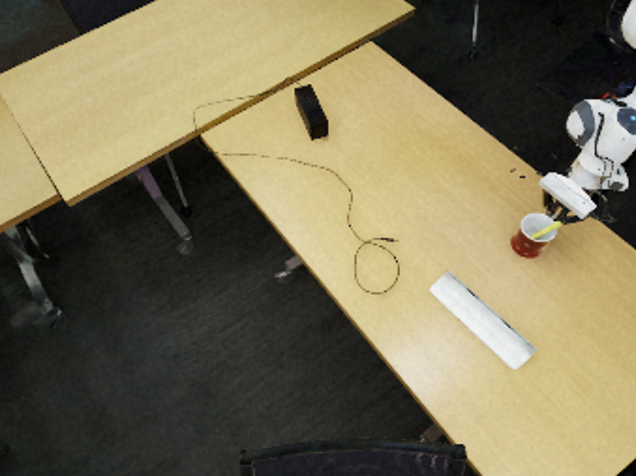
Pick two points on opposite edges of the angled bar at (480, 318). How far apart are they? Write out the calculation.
Real size ≈ 29.8 cm
Endpoints: (439, 279), (525, 360)
Size in pixels = √((525 − 439)² + (360 − 279)²) = 118 px
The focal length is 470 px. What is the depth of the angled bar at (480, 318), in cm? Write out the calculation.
Depth = focal length × real size / size in pixels = 470 × 29.8 / 118 = 118.7 cm
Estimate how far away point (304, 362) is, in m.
2.010
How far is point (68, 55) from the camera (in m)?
1.895
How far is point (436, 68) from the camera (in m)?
2.767
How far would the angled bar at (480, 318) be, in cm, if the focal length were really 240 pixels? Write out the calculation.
Depth = focal length × real size / size in pixels = 240 × 29.8 / 118 = 60.6 cm
